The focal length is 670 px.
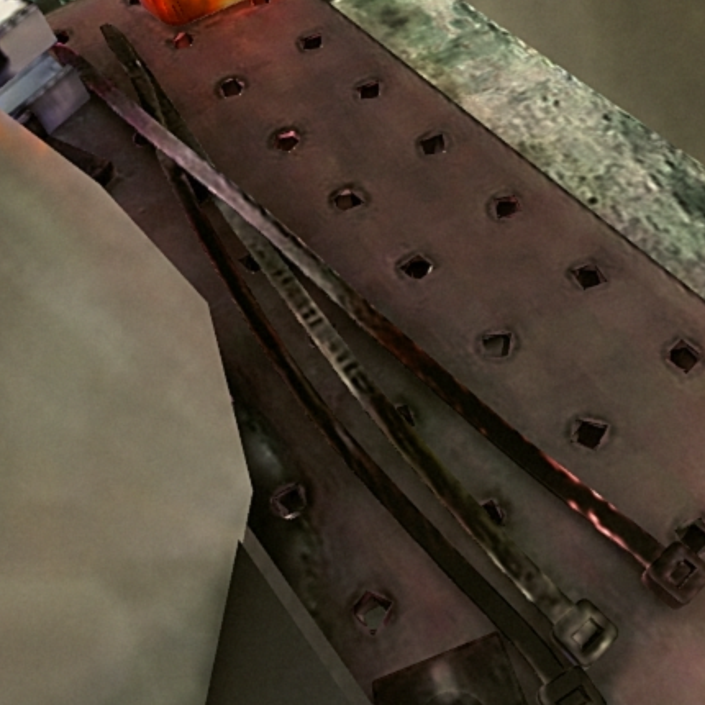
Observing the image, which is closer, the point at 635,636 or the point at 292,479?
the point at 635,636

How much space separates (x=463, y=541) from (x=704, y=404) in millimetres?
52

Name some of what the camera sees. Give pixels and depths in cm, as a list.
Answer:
- cable tie (477, 523): 11.1 cm

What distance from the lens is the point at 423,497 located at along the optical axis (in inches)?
4.65

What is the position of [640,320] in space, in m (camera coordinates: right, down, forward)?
(0.057, -0.006, 0.130)

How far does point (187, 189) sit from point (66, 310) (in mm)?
103

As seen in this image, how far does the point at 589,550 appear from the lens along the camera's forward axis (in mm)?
109

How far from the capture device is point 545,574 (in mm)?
104

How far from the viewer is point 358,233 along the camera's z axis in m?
0.152

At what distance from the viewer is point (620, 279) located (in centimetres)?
13.6

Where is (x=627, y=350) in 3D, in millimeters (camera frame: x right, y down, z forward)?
(54, 0, 127)

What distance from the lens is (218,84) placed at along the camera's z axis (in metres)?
0.184

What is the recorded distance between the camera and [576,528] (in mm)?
111

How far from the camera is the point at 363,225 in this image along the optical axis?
0.501 ft

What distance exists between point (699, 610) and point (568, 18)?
696mm

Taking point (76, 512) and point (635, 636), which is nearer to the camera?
point (76, 512)

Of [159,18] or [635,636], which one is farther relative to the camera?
[159,18]

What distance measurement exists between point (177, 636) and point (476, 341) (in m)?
0.085
